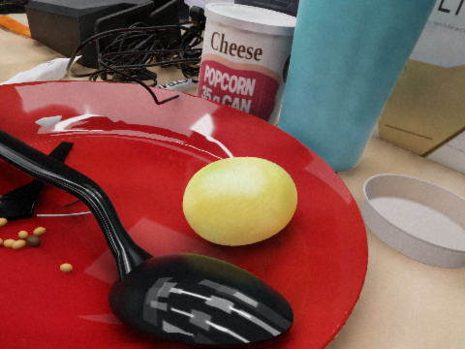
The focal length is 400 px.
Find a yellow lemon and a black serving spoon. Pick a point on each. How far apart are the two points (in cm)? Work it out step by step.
Yellow lemon: at (253, 196), depth ≈ 17.8 cm
Black serving spoon: at (182, 299), depth ≈ 14.0 cm
Offset across the image ≈ 4.3 cm
Depth offset = 17.8 - 14.0 = 3.8 cm
Straight-line distance = √(offset across the image² + depth offset²) = √(4.3² + 3.8²) = 5.7 cm
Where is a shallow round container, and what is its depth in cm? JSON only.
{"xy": [402, 200], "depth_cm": 27.5}
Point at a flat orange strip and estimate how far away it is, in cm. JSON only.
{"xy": [15, 27], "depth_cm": 47.0}
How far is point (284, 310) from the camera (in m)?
0.14
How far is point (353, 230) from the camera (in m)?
0.20
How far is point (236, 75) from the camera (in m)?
0.30
